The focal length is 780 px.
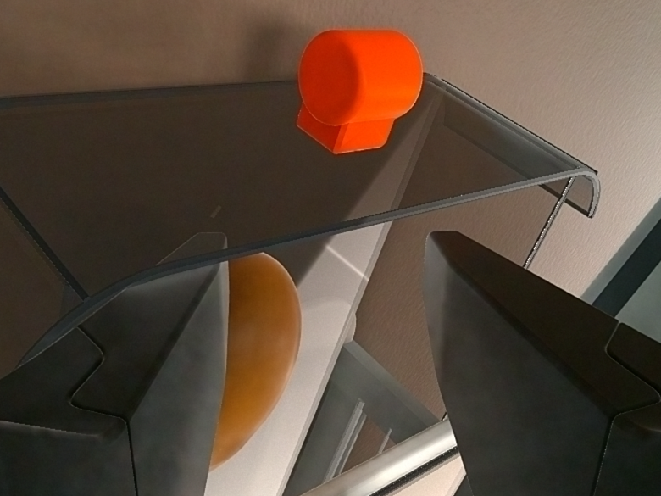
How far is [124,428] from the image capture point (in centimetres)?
5.9

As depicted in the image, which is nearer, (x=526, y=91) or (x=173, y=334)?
(x=173, y=334)

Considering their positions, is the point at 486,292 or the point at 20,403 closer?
the point at 20,403

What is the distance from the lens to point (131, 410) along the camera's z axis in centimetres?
6.1

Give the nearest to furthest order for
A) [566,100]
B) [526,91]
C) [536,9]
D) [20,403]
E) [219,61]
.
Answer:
1. [20,403]
2. [219,61]
3. [536,9]
4. [526,91]
5. [566,100]

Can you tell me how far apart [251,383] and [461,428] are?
5.9 centimetres

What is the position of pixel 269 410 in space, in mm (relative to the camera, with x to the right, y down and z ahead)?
(-12, 33, 157)

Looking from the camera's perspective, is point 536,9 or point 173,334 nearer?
point 173,334

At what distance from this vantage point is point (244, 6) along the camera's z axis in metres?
0.138

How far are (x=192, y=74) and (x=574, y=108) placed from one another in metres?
0.154

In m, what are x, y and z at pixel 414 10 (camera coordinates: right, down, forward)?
(0.018, -0.052, 0.171)

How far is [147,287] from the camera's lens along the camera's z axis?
0.086 meters

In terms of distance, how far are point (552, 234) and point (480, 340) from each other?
229 mm

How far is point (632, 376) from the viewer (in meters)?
0.068

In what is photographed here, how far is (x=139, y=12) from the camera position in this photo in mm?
124

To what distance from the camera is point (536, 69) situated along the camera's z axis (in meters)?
0.223

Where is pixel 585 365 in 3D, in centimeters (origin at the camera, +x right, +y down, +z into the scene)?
(2.2, 1.0, 7.0)

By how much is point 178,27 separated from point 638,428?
0.100m

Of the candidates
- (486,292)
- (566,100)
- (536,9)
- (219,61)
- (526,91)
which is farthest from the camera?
(566,100)

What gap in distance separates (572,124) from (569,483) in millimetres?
208

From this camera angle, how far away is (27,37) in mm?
113

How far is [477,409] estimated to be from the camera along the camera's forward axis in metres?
0.091

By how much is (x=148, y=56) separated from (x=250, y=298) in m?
0.047
